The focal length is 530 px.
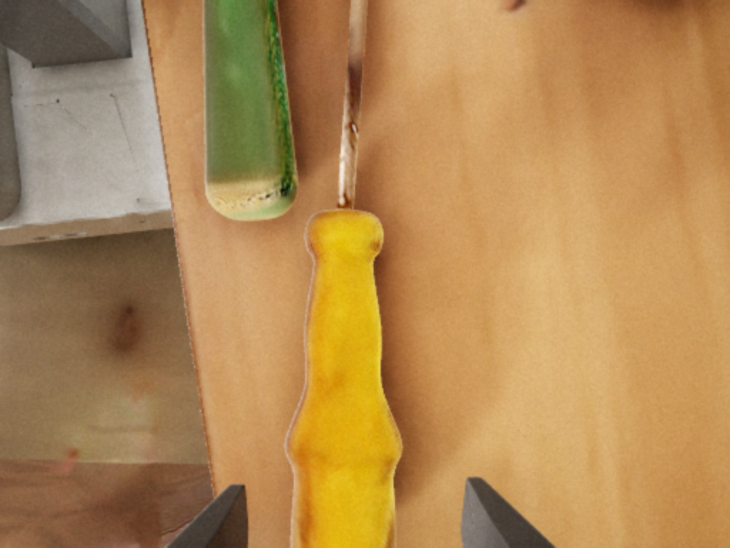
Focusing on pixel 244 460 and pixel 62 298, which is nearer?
pixel 244 460

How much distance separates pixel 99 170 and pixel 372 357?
2.052 feet

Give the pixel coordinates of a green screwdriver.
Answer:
(235, 143)

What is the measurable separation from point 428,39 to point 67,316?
92.3cm

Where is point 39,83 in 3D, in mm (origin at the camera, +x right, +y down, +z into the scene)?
(-394, -230, 638)

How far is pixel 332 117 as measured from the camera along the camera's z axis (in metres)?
0.14

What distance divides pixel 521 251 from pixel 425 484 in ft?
0.21

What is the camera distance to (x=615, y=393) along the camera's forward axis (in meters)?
0.14

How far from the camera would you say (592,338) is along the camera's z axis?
0.14m

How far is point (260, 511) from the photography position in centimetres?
13.8

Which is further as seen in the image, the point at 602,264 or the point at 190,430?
the point at 190,430

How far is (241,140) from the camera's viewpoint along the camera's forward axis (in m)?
0.12

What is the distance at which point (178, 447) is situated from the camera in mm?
892

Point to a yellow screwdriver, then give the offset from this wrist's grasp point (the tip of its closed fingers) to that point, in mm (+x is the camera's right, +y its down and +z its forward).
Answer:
(344, 483), offset (-2, -2, 7)

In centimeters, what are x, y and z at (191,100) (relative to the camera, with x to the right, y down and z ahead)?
(-4.5, -4.5, 13.7)

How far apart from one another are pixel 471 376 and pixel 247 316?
0.06 metres

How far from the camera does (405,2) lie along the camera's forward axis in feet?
0.45

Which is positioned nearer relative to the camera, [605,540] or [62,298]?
[605,540]

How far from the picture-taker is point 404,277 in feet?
0.45
